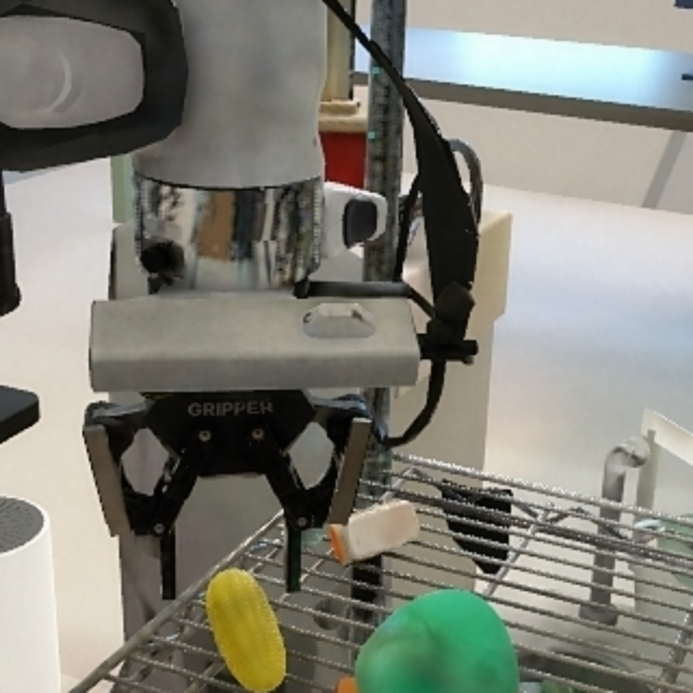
In reality, the yellow toy corn is 3.2 centimeters wide.
The camera is separated from the yellow toy corn by 65.1 centimeters.
